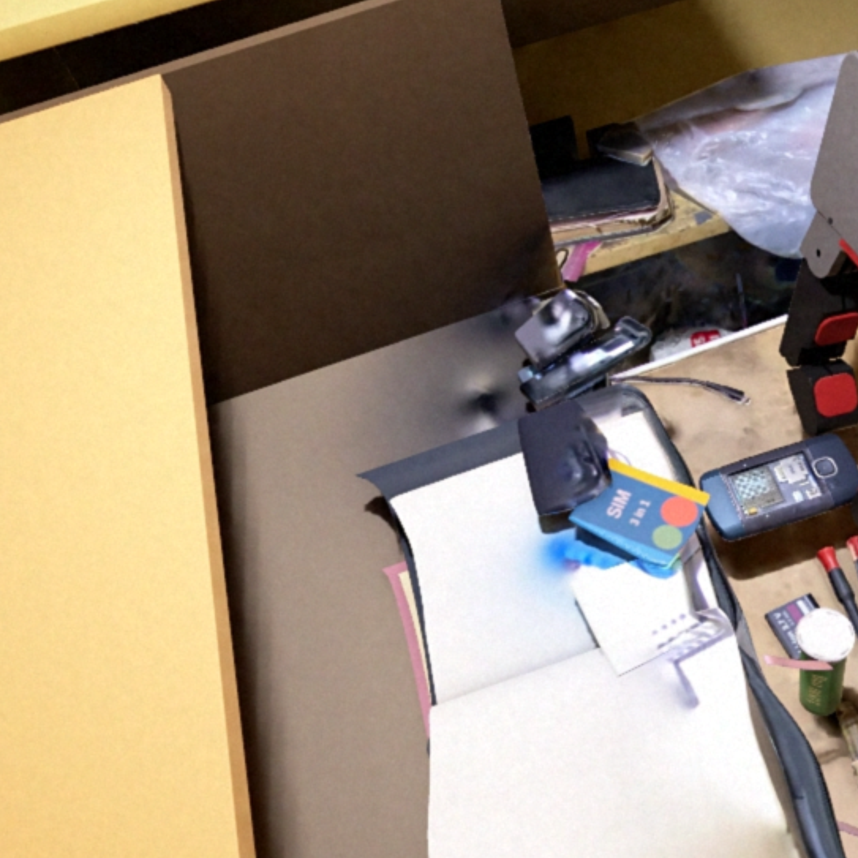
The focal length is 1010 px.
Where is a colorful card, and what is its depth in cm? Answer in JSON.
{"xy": [639, 522], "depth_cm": 60.3}
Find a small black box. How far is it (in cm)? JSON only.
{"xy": [558, 479], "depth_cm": 62.4}
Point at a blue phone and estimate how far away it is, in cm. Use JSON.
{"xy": [781, 477], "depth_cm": 75.6}
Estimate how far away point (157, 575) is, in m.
0.386
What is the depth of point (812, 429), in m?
0.771
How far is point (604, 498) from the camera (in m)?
0.617
